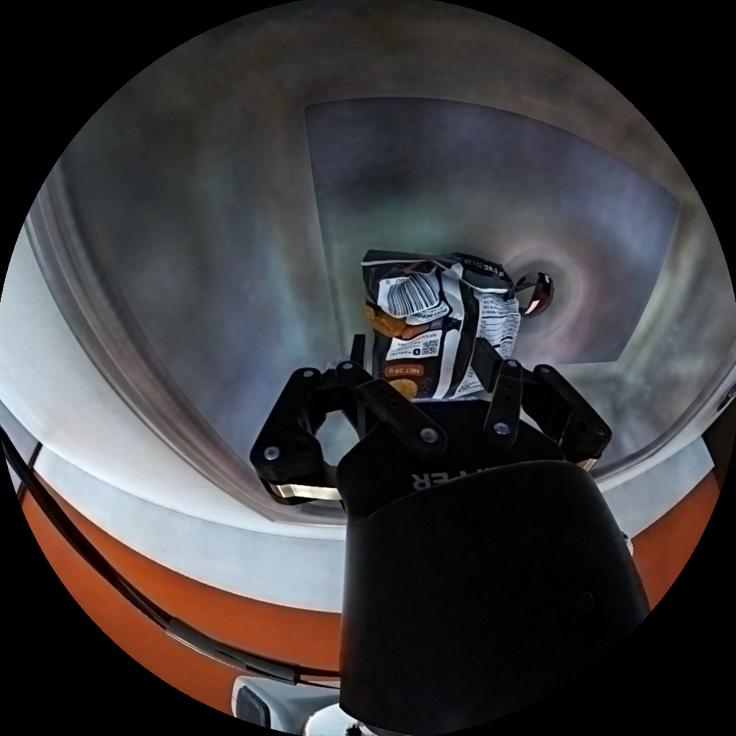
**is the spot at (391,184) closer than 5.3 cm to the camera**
No.

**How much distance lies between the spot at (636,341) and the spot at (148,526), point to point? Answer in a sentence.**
From the spot at (636,341) to the spot at (148,526) it is 77.2 cm.

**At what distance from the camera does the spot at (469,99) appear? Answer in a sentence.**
Measured from the camera, the spot at (469,99) is 7.6 cm away.

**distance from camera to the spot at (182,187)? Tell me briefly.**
The depth of the spot at (182,187) is 6.8 cm.

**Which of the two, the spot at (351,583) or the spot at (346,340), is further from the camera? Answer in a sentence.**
Ranking the spot at (351,583) and the spot at (346,340) by depth, the farther comes out as the spot at (346,340).

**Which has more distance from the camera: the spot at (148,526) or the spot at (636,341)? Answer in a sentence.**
When the spot at (636,341) and the spot at (148,526) are compared by camera distance, the farther is the spot at (148,526).

